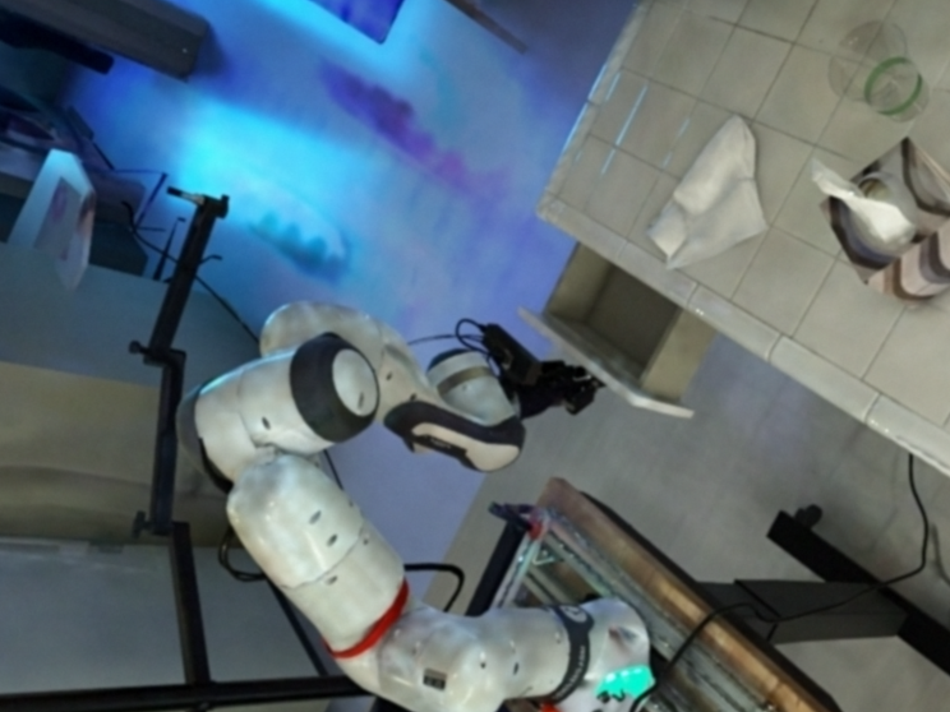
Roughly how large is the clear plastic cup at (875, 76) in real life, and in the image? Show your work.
Actual size ~ 12.2 cm
Endpoints: (853, 29), (896, 122)
Size in the image = sqrt((896 - 853)**2 + (122 - 29)**2) = 102 px
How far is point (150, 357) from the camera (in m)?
1.284
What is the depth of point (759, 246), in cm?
119.2
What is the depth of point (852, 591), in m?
1.767
